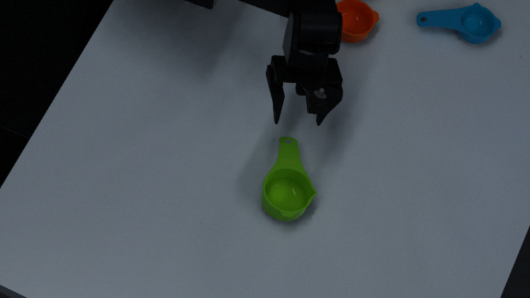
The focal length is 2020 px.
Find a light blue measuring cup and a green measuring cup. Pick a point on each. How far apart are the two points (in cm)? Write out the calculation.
Light blue measuring cup: at (477, 27), depth ≈ 339.2 cm
Green measuring cup: at (289, 180), depth ≈ 314.9 cm
Offset in the image plane ≈ 39.5 cm
Depth offset = 339.2 − 314.9 = 24.3 cm
Total distance = √(offset in the image plane² + depth offset²) = √(39.5² + 24.3²) = 46.4 cm
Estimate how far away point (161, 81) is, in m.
3.206
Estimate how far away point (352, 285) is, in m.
3.091
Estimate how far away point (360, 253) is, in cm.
312.3
